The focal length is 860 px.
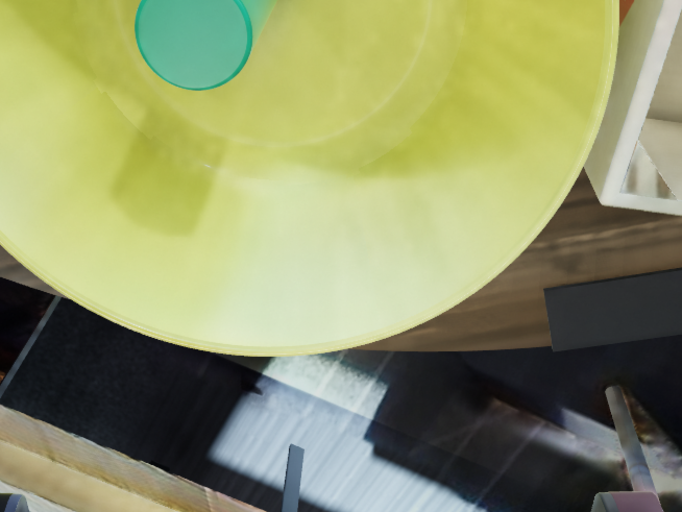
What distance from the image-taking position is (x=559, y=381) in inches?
64.95

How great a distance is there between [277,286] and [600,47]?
11.5 centimetres

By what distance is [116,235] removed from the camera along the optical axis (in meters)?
0.256

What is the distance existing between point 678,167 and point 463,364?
4.688 feet

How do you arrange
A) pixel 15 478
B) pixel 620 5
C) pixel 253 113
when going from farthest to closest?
pixel 15 478, pixel 253 113, pixel 620 5

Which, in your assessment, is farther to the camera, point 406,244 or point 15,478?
point 15,478

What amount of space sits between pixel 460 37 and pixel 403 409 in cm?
150.2

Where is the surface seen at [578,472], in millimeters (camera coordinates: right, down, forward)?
(473, 433, 1766)

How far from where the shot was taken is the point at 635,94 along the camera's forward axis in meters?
0.208

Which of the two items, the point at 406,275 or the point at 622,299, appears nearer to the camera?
the point at 406,275

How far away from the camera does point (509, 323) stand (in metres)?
0.319

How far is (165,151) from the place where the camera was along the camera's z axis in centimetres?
27.7

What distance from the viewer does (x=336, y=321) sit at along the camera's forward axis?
0.249 m

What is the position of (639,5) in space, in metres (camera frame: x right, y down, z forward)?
(0.073, -0.061, 0.212)

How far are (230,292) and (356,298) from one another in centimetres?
3.8

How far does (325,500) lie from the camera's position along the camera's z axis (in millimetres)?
1853

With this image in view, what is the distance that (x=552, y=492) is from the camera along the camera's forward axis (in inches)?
70.81

